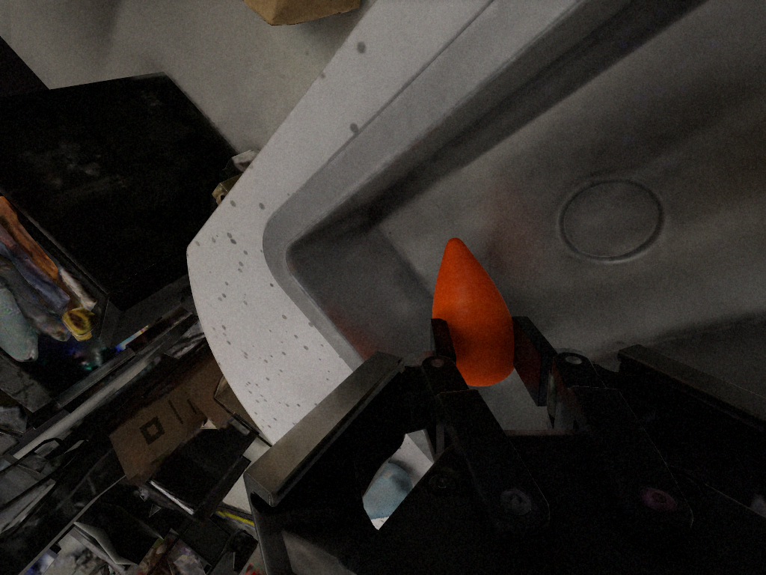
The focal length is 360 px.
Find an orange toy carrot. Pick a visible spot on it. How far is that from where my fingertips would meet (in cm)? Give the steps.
Where the fingertips would meet: at (477, 333), depth: about 16.7 cm
Orange toy carrot: at (477, 345), depth: about 15.4 cm
Forward = object depth - fingertip depth = 15.4 - 16.7 = -1.3 cm
Right of the fingertips: about -0.3 cm
Down from the fingertips: about 0.3 cm
Distance = sqrt(forward^2 + right^2 + down^2) = sqrt((-1.3)^2 + (-0.3)^2 + 0.3^2) = 1.4 cm
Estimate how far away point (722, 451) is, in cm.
9.1
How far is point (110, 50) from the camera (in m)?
0.91
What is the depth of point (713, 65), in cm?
12.3
